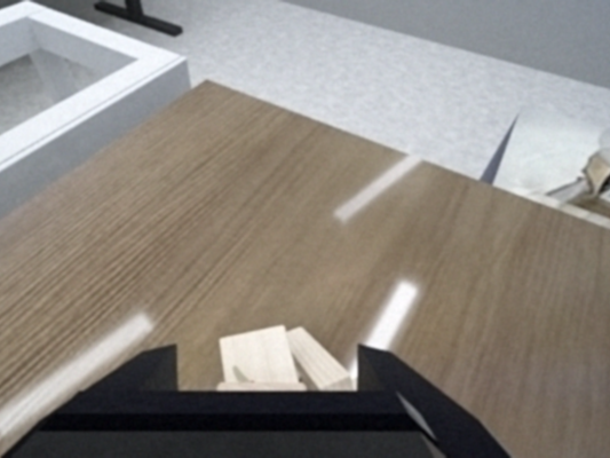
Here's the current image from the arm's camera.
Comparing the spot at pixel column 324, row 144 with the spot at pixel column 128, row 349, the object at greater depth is the spot at pixel column 324, row 144.
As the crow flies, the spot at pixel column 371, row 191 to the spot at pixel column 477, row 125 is 162 cm.
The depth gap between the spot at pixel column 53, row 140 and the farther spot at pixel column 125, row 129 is 6 cm.
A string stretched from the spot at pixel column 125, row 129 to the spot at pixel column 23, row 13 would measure 25 cm.
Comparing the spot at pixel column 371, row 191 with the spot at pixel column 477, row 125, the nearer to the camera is the spot at pixel column 371, row 191.
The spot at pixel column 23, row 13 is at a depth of 44 cm.
